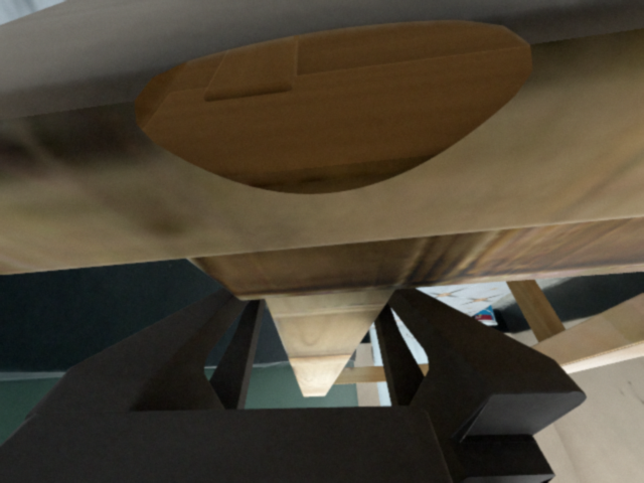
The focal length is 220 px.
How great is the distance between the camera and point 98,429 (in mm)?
35

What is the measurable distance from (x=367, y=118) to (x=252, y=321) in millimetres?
93

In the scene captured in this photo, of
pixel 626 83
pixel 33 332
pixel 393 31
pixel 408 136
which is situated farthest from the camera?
pixel 33 332

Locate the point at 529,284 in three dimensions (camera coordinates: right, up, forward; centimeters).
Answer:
(28.9, -5.9, 30.0)

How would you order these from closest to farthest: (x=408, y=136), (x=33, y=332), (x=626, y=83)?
(x=626, y=83) → (x=408, y=136) → (x=33, y=332)

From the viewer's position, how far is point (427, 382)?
0.197ft

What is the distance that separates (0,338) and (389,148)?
0.429 m

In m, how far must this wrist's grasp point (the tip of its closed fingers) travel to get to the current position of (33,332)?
0.377

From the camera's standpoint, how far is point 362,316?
0.096 m

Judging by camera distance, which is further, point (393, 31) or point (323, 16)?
point (393, 31)

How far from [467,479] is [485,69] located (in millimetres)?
85

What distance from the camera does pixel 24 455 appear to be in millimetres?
32

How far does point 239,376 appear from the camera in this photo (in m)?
0.086

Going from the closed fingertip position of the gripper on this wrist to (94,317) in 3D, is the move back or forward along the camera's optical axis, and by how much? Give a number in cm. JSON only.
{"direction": "forward", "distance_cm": 18.7}

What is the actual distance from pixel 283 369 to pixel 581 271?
936 millimetres

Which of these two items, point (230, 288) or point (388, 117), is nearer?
point (388, 117)

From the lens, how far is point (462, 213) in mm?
21

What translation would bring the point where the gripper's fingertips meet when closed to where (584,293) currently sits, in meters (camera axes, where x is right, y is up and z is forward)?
(1.378, -0.256, 1.015)

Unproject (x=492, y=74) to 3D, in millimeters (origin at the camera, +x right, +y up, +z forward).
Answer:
(32, 31, 41)

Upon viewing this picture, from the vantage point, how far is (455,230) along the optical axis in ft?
0.075

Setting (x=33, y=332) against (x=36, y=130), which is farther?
(x=33, y=332)

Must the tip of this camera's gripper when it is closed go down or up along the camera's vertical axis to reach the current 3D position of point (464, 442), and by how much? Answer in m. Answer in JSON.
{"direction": "down", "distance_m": 0.030}

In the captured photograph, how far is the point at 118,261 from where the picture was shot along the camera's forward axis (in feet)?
0.083

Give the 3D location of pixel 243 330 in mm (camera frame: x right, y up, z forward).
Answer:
(-35, -40, 96)

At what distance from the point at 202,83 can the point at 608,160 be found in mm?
79

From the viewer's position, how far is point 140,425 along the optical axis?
0.115 ft
